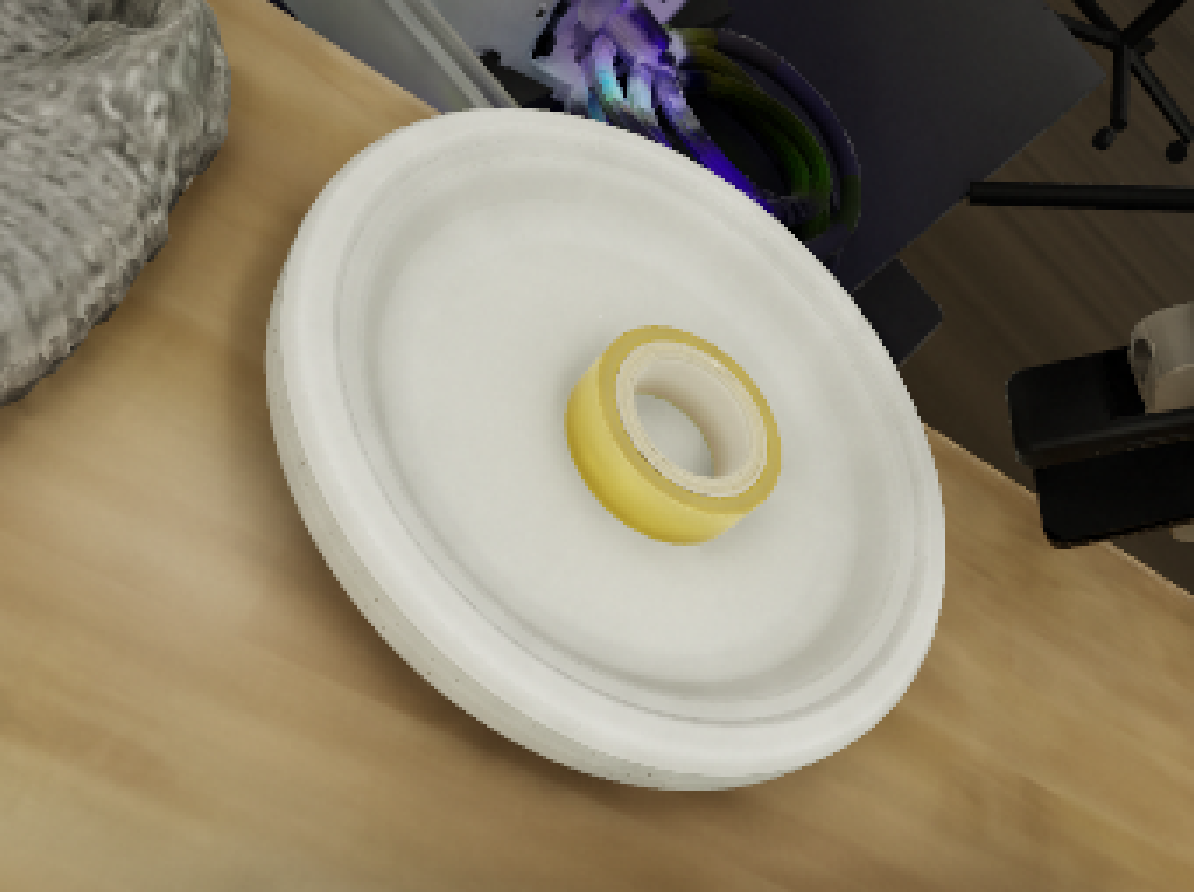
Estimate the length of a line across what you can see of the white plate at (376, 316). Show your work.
Physical size ≈ 14.5 cm
Edge pixels: (329, 178), (874, 723)
Apparent size = sqrt((874 - 329)^2 + (723 - 178)^2) = 771 px
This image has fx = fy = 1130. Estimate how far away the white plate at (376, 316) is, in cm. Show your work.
Distance = focal length * physical size / apparent size = 1130 * 14.5 / 771 = 21.3 cm
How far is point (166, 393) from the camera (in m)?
0.201
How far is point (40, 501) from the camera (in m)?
0.181
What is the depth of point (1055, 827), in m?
0.270
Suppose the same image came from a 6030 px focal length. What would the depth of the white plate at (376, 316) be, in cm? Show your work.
Distance = focal length * physical size / apparent size = 6030 * 14.5 / 771 = 113.4 cm
